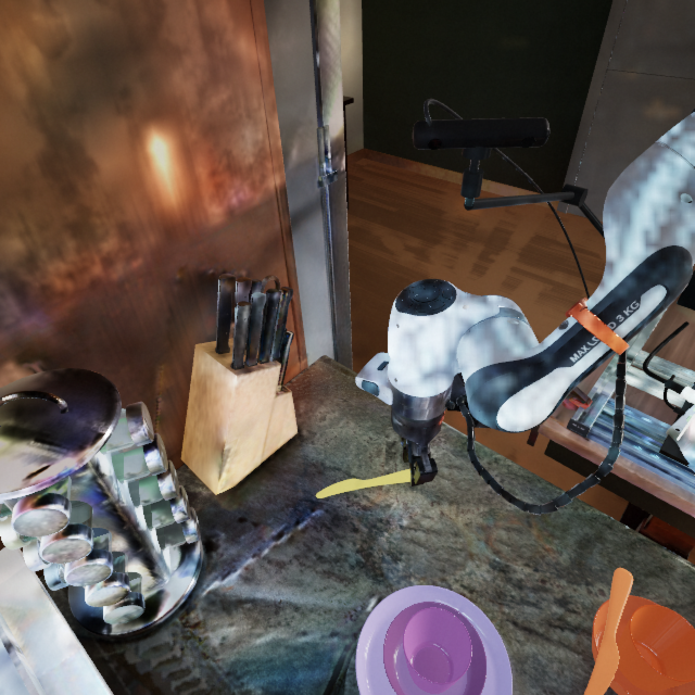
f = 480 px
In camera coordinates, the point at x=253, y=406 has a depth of 74cm.
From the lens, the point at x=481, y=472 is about 57cm away.
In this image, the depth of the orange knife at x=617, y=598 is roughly 60cm.
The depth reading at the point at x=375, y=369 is 68cm.
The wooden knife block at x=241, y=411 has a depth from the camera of 72cm.
